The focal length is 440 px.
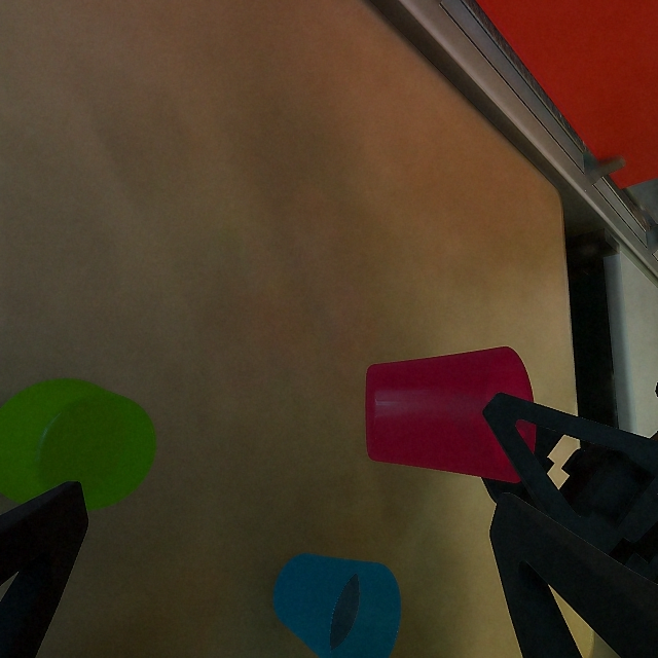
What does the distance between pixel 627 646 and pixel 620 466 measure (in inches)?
6.60

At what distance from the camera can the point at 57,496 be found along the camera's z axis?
9.2 centimetres

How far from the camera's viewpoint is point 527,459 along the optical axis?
0.692 feet

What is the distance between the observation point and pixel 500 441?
217 mm

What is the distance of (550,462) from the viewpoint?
0.29 meters

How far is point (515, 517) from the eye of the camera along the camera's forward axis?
0.320 ft

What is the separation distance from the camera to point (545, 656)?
85mm

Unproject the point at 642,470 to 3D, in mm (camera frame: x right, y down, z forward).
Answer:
(142, 64, 198)

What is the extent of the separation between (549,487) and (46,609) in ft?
0.65

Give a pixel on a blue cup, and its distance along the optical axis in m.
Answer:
[328,600], 0.311 m

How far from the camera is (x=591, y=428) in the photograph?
0.21 meters

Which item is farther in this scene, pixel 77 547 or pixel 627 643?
pixel 77 547

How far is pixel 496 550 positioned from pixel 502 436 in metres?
0.12

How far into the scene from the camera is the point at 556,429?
0.696 ft

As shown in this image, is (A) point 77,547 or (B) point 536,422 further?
(B) point 536,422

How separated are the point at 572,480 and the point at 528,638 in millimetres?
242

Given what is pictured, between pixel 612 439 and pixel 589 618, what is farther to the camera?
pixel 612 439

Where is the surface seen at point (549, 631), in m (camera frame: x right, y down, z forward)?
(0.045, 0.061, 0.088)
